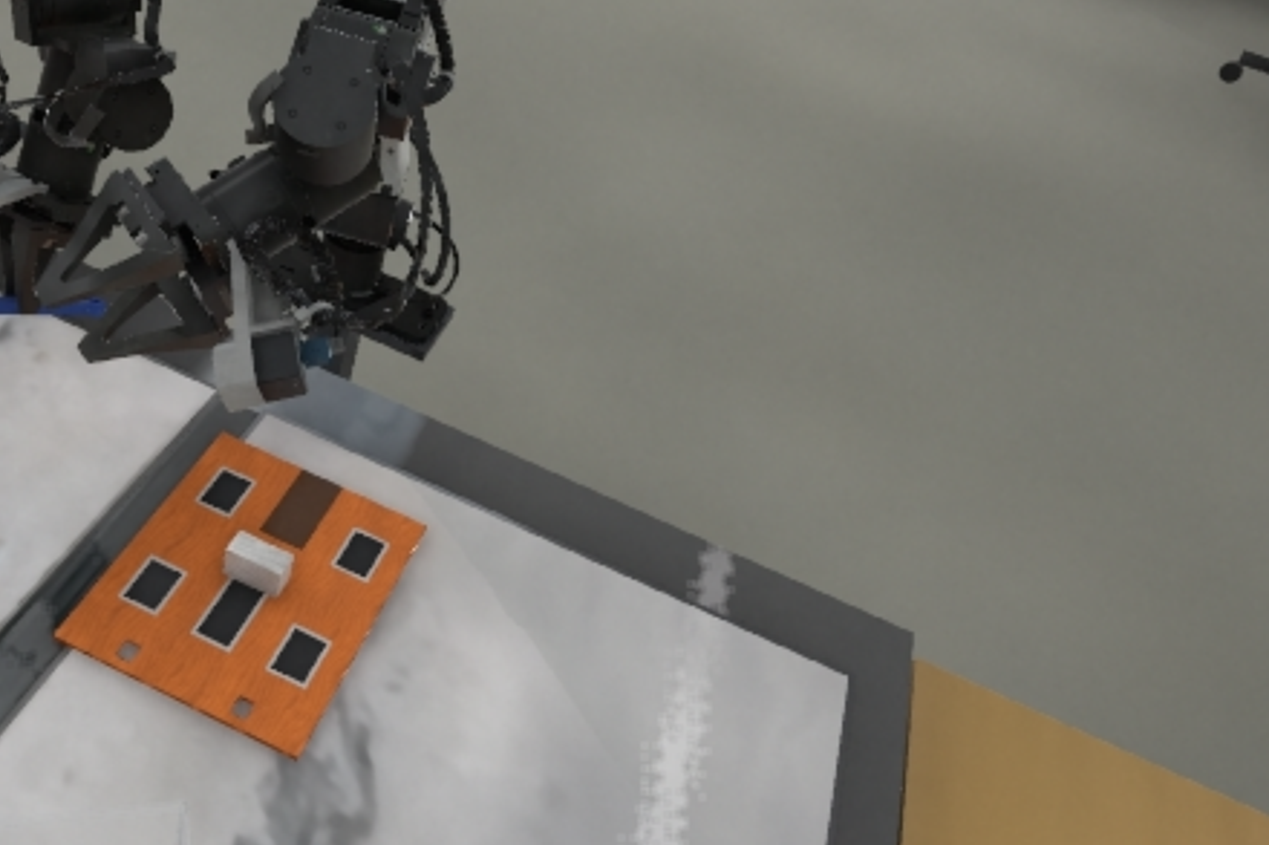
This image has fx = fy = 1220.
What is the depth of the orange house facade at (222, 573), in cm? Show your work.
True size ≈ 18.8 cm
Opposite edges: (141, 530), (359, 645)
Apparent size = √((359 - 141)² + (645 - 530)²) = 246 px
Distance from the camera = focal length · true size / apparent size = 1220 · 18.8 / 246 = 93.2 cm
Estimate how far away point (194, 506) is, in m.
0.958
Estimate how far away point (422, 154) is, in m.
0.619
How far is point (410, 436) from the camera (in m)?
1.079
